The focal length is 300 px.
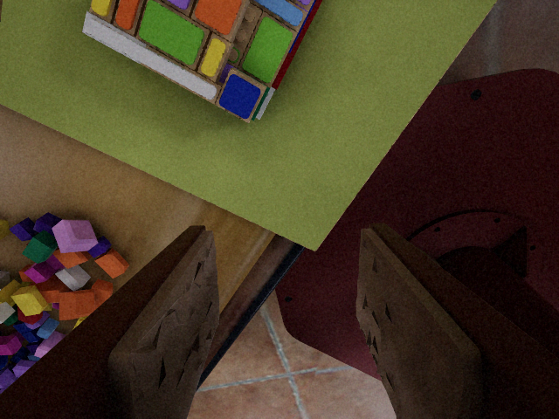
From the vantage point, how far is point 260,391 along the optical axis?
1038mm

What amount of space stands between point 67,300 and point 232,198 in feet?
0.39

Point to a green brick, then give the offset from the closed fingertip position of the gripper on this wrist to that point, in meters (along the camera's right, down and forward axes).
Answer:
[47, 245], offset (-0.132, 0.005, 0.100)

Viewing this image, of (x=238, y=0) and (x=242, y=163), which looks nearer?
(x=238, y=0)

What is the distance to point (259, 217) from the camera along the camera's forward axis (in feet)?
0.59

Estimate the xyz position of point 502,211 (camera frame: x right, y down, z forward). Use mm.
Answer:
(337, 3, 456)

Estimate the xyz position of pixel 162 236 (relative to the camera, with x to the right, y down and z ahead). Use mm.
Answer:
(-73, 17, 190)

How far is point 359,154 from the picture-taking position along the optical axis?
0.534 ft

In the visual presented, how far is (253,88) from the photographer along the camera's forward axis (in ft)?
0.40

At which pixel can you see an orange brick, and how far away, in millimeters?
(106, 259), 188 millimeters

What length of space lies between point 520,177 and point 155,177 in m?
0.49

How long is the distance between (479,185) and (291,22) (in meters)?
0.43

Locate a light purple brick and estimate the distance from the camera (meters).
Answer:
[65,233], 0.168 meters

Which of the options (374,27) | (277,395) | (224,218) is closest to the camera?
(374,27)

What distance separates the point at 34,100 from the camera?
0.15 metres

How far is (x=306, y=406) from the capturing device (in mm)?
1076

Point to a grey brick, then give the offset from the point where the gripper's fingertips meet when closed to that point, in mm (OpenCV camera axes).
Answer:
(72, 276), offset (-134, 28, 122)

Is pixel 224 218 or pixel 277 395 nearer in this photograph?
pixel 224 218

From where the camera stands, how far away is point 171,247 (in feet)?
0.18

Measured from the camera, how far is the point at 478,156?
418 mm

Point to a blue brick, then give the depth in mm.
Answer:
(45,330), 213 mm

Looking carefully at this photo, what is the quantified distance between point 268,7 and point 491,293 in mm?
429

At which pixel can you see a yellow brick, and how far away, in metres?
(28, 298), 0.181 metres
